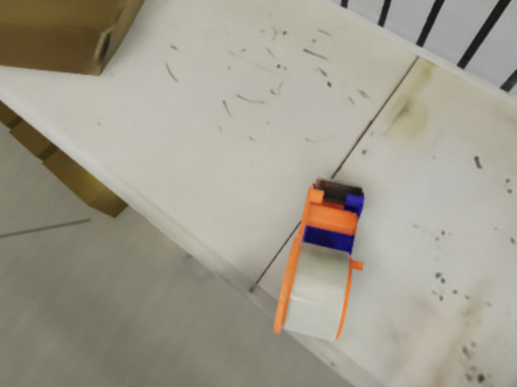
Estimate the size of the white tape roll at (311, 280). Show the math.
Real size ≈ 7.6 cm
Edges: (309, 335), (328, 248)
Size in the image = √((328 − 309)² + (335 − 248)²) = 89 px
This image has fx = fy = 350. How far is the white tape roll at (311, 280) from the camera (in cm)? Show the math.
Distance from the camera = focal length × real size ÷ size in the image = 350 × 7.6 ÷ 89 = 29.9 cm
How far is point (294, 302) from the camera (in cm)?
29.0
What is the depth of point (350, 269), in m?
0.30
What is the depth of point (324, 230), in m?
0.39
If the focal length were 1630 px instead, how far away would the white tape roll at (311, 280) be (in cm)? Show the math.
Distance from the camera = focal length × real size ÷ size in the image = 1630 × 7.6 ÷ 89 = 139.2 cm
